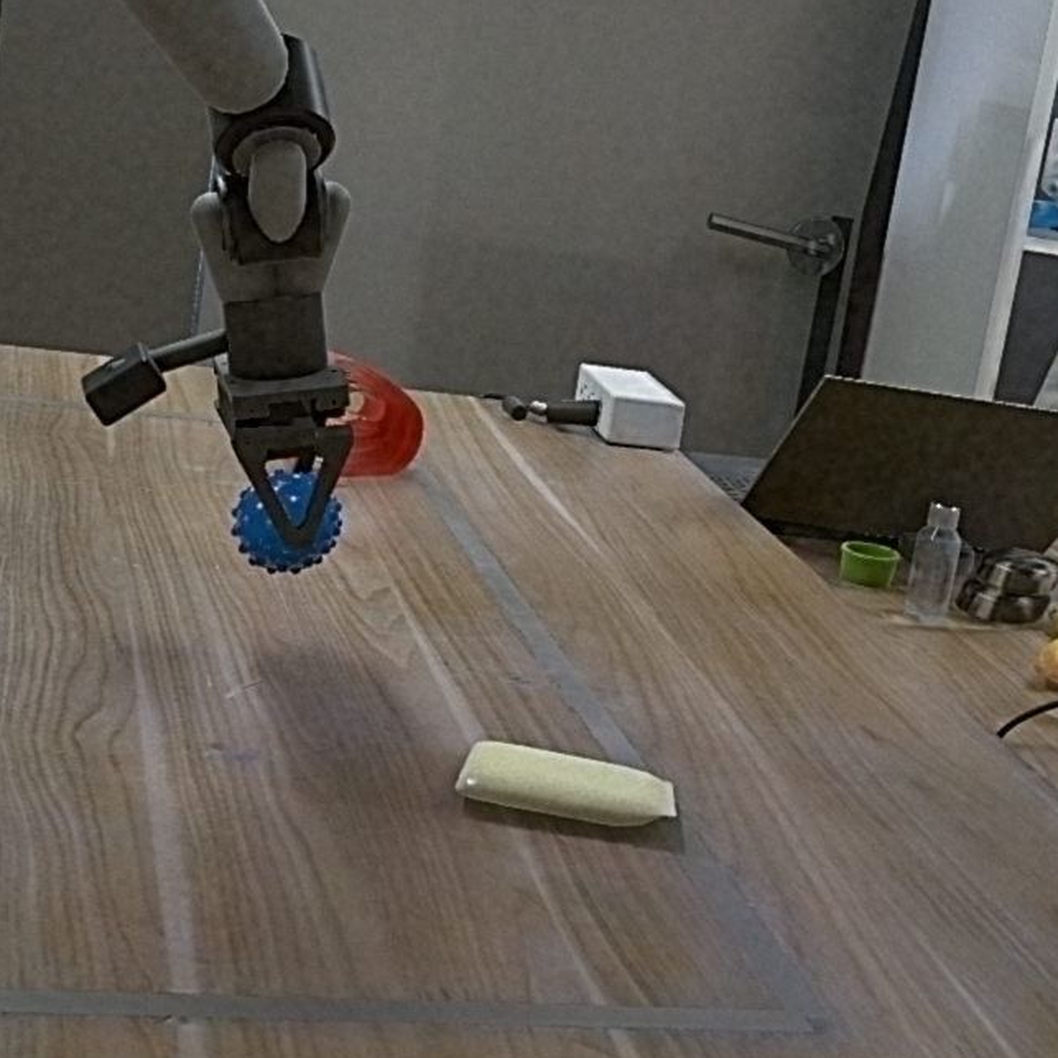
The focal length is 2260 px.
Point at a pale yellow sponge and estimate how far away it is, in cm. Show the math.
Pixel: (612, 792)
Opposite edges: (464, 765), (674, 807)
Size in pixels = sqrt((674 - 464)^2 + (807 - 765)^2) = 214 px
Actual size ≈ 10.8 cm
Depth = focal length * actual size / size in pixels = 2260 * 10.8 / 214 = 114.1 cm
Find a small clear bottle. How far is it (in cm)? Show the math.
Pixel: (937, 533)
Opposite edges: (922, 623), (946, 502)
Size in pixels = sqrt((946 - 922)^2 + (623 - 502)^2) = 123 px
Actual size ≈ 9.6 cm
Depth = focal length * actual size / size in pixels = 2260 * 9.6 / 123 = 176.4 cm
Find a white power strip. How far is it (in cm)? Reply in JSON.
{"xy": [637, 426], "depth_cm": 203.4}
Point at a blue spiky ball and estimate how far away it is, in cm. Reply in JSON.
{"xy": [280, 556], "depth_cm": 129.6}
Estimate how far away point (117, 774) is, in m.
1.100
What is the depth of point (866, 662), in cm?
149.3
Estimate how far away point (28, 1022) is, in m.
0.849
